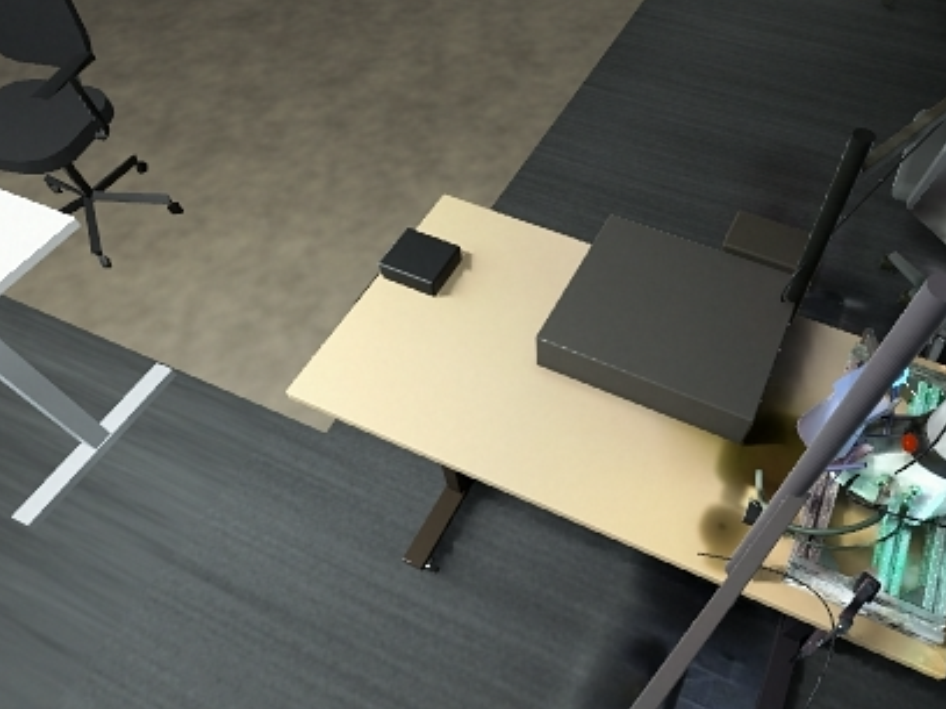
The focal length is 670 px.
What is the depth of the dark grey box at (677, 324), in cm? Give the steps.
True span ≈ 41.0 cm
Edge pixels: (569, 283), (773, 362)
Span in pixels = sqrt((773 - 569)^2 + (362 - 283)^2) = 219 px
Depth = focal length * true span / span in pixels = 670 * 41.0 / 219 = 125.4 cm
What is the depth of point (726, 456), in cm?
120.6
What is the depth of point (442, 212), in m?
1.510
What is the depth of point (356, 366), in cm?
129.1
